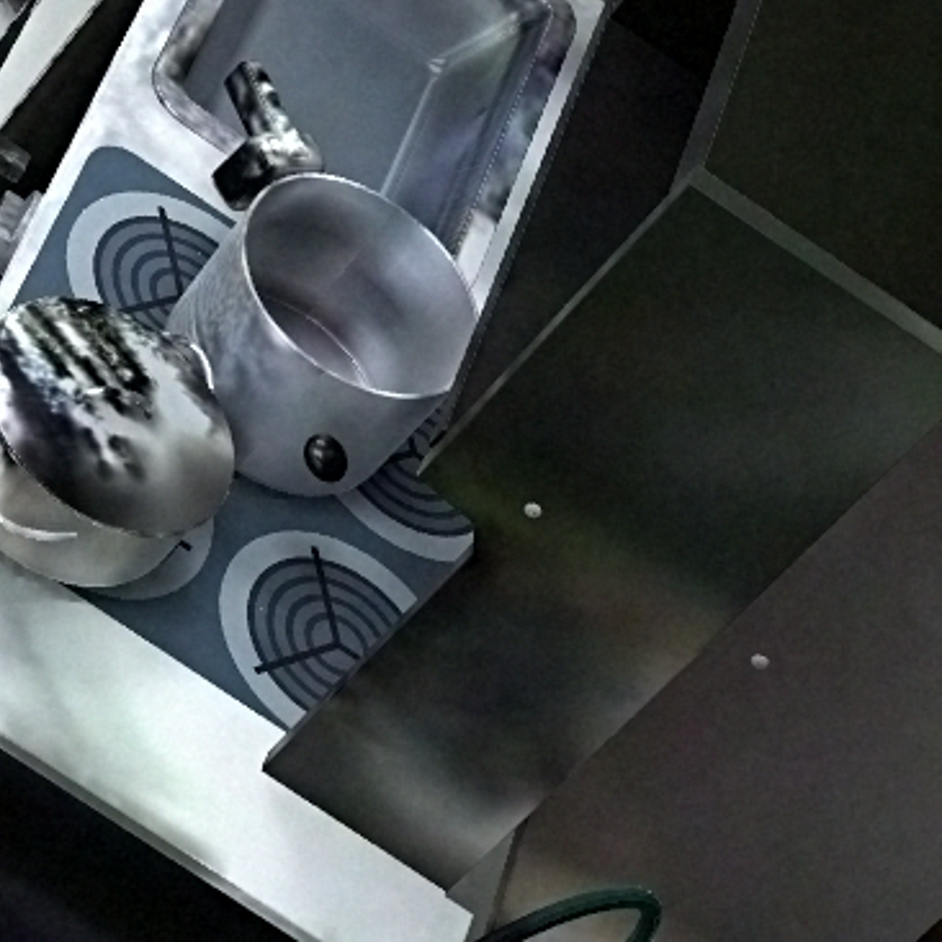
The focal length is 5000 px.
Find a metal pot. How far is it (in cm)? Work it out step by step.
Pixel: (60, 415)
Opposite edges: (6, 314), (209, 517)
Apparent span = sqrt((209 - 6)**2 + (517 - 314)**2) = 287 px
Actual span ~ 12.1 cm
Depth = focal length * actual span / apparent span = 5000 * 12.1 / 287 = 210.8 cm
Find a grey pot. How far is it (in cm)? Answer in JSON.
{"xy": [335, 279], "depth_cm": 226.8}
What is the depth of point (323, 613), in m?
2.18
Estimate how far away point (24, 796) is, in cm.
214.7
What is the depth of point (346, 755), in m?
2.08
